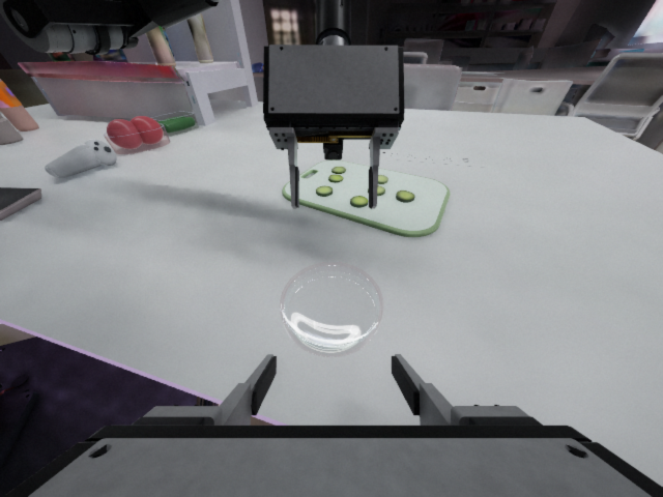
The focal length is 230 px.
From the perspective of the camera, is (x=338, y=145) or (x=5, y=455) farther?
(x=5, y=455)

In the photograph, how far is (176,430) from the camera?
72 millimetres

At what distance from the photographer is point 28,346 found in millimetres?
587

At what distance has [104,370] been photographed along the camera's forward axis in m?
0.543

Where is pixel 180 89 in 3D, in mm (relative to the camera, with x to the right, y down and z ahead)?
(-491, -518, 744)

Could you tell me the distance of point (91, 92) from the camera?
83.3 centimetres

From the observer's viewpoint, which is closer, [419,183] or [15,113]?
[419,183]

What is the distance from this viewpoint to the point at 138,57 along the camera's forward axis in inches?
40.66

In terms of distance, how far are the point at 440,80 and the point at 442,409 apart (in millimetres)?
1196

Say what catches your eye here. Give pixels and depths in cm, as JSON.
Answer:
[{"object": "red tomato", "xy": [116, 128], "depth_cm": 57.4}, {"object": "clear round shallow dish", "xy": [344, 313], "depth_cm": 22.0}]

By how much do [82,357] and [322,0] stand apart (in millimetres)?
873

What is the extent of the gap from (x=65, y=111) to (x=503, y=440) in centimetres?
152.4

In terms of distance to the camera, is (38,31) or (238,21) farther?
(238,21)

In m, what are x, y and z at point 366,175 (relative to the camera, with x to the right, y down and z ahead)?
(0.073, -0.153, 0.479)

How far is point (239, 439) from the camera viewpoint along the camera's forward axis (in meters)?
0.068

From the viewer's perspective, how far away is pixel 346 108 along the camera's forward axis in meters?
0.247

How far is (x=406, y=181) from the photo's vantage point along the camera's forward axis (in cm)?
45.6

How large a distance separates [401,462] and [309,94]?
294 millimetres
